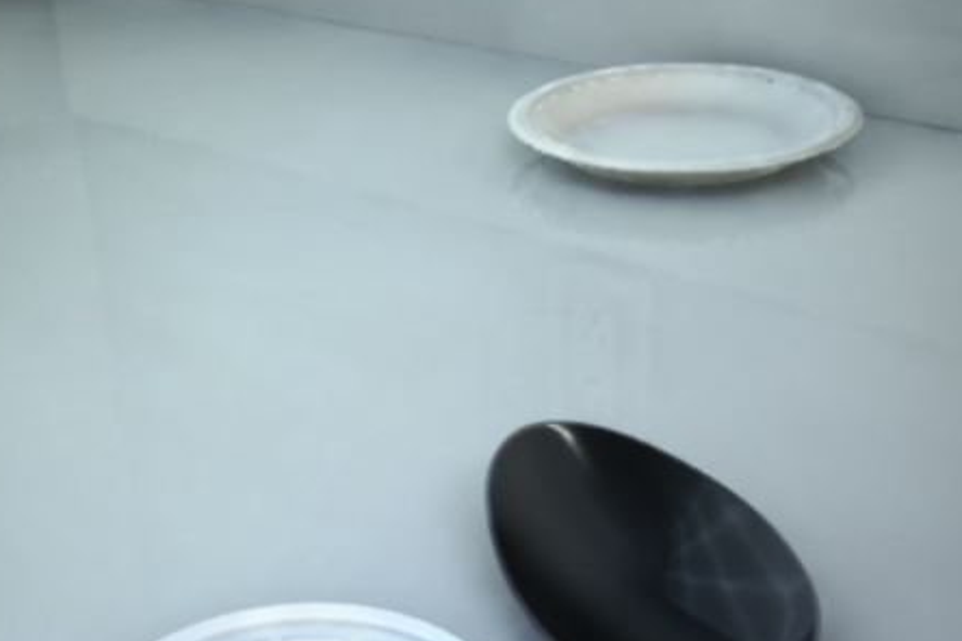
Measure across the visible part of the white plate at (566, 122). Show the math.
Actual size ≈ 14.7 cm
Edges: (509, 124), (861, 124)
Apparent size = 861 - 509 = 352 px
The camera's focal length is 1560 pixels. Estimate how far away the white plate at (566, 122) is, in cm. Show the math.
Depth = focal length · actual size / apparent size = 1560 · 14.7 / 352 = 65.1 cm
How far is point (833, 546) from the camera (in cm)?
40.1
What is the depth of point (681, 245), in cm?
59.1
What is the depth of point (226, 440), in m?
0.47
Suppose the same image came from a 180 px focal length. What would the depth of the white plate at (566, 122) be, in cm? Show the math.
Depth = focal length · actual size / apparent size = 180 · 14.7 / 352 = 7.5 cm
